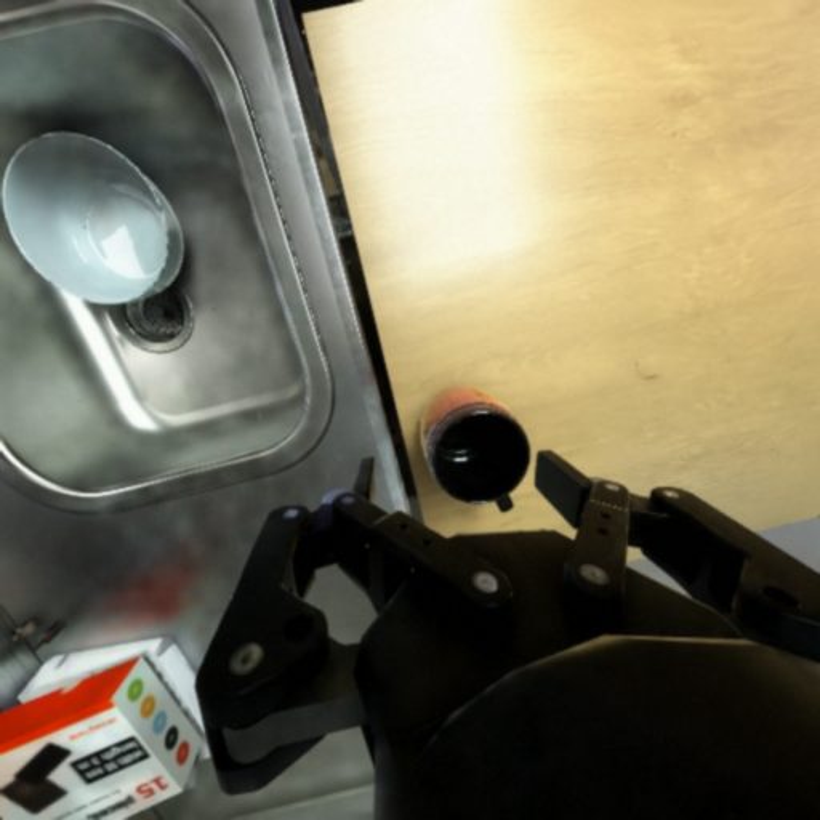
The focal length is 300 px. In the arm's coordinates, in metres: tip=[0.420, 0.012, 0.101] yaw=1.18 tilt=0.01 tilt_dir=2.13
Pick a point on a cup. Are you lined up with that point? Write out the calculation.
Cup: at (479, 454)
Going straight down, the gripper lands at: (419, 394)
Offset right in the picture ≈ 0.069 m
Offset up in the picture ≈ -0.070 m
Picture right, in the arm's axes = (cos(yaw), sin(yaw)) = (cos(1.18), sin(1.18)) = (0.381, 0.925)
Picture up, in the arm's axes = (-sin(yaw), cos(yaw)) = (-0.925, 0.381)
Move = offset right × picture right + offset up × picture up = 0.069 × (0.381, 0.925) + (-0.070) × (-0.925, 0.381) = (0.091, 0.037) m
Target = tip + move = (0.420, 0.012) + (0.091, 0.037) = (0.511, 0.049) m
Distance to move = √(0.091² + 0.037²) = 0.098 m
Lined up (within 0.02 m)? 0.098 ≥ 0.02, so no
